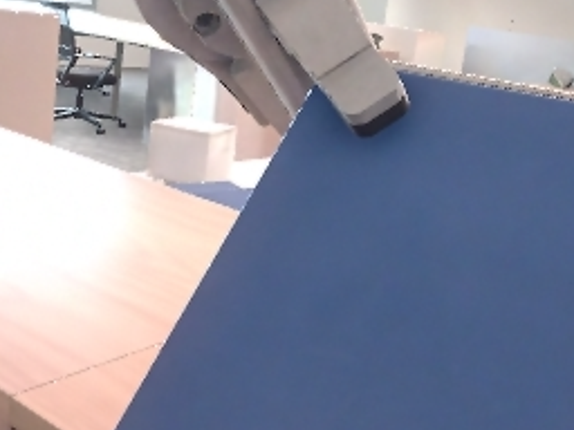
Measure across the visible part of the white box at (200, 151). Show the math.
True size ≈ 17.4 cm
Endpoints: (148, 147), (232, 154)
Apparent size = sqrt((232 - 148)^2 + (154 - 147)^2) = 84 px
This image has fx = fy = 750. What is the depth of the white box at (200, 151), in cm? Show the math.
Depth = focal length * true size / apparent size = 750 * 17.4 / 84 = 155.4 cm
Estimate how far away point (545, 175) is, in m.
0.18
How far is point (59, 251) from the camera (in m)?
0.69
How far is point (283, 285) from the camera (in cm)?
18.4
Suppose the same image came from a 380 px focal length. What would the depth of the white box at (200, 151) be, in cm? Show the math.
Depth = focal length * true size / apparent size = 380 * 17.4 / 84 = 78.7 cm
